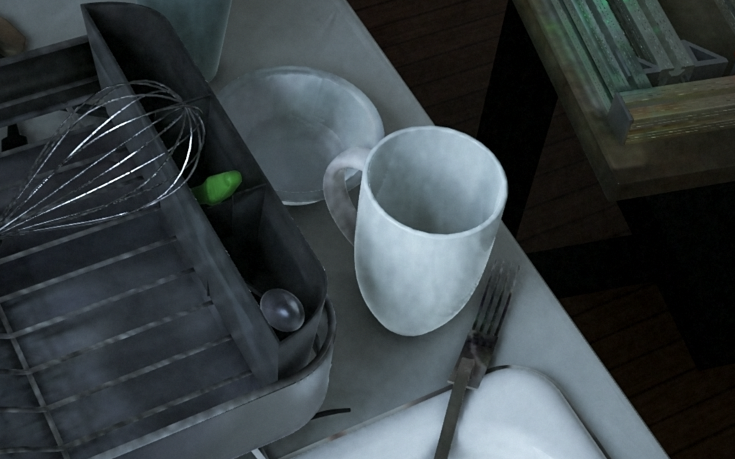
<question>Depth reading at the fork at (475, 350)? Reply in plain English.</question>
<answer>Roughly 90.7 cm from the viewpoint.</answer>
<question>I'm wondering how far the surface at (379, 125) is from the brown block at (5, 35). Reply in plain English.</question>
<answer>approx 32.7 cm</answer>
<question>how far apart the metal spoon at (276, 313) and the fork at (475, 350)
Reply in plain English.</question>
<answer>My estimate is 24.3 cm.</answer>
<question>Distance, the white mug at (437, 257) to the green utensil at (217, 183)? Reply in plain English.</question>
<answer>My estimate is 14.9 cm.</answer>
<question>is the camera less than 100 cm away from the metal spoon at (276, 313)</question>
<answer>Yep</answer>
